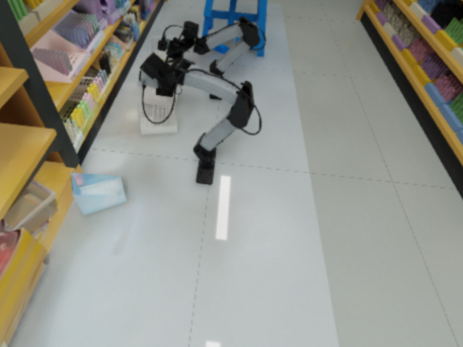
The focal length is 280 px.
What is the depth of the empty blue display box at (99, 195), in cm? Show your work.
Real span ≈ 13.5 cm
Opposite edges: (92, 174), (103, 208)
Apparent span = √((103 − 92)² + (208 − 174)²) = 36 px
Depth = focal length × real span ÷ apparent span = 280 × 13.5 ÷ 36 = 105.0 cm
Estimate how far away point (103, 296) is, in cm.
87.7
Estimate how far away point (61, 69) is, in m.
1.031
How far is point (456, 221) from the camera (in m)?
1.115
